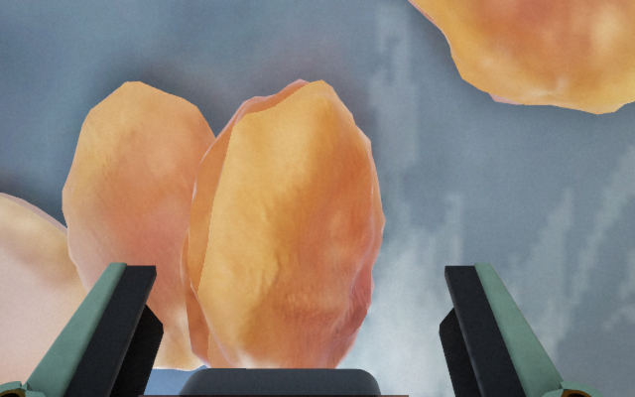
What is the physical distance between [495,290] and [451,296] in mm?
10

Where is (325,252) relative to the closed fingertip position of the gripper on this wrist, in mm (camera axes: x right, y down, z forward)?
(7, -6, 3)

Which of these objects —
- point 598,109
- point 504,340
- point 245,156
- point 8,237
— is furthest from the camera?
point 8,237

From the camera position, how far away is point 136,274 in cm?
17.2

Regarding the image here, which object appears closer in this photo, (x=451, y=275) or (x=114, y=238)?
(x=451, y=275)

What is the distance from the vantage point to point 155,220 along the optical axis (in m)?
0.201

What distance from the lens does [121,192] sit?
0.198 m

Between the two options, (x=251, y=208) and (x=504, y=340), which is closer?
(x=504, y=340)

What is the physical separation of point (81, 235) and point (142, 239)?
18 mm

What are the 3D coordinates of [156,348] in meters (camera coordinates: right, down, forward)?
(-0.041, 0.039, 0.177)

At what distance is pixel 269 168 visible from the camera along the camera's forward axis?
0.565ft

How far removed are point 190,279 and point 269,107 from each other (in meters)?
0.049

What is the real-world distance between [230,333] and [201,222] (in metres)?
0.030

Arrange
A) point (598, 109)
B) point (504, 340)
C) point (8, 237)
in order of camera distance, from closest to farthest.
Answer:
point (504, 340) → point (598, 109) → point (8, 237)

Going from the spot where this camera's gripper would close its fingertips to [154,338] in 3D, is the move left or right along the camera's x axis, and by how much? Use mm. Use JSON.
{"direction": "left", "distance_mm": 38}

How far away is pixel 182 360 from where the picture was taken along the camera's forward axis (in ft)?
0.775

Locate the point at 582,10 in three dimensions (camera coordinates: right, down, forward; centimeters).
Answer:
(6.8, -4.8, 17.7)

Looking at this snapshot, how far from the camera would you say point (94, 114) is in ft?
0.639

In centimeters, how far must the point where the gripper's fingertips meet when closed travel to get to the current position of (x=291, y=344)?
2.1

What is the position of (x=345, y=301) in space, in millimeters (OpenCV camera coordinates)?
(8, 30, 204)

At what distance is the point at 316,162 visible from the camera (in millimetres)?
176

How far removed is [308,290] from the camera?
0.192 metres

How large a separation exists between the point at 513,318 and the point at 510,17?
77mm

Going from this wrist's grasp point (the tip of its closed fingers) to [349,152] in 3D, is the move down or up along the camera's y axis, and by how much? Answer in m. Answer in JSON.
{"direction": "up", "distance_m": 0.034}

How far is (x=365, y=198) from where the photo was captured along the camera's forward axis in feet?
0.644

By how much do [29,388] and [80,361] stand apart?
1.6 cm

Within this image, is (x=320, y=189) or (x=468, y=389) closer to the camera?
(x=468, y=389)
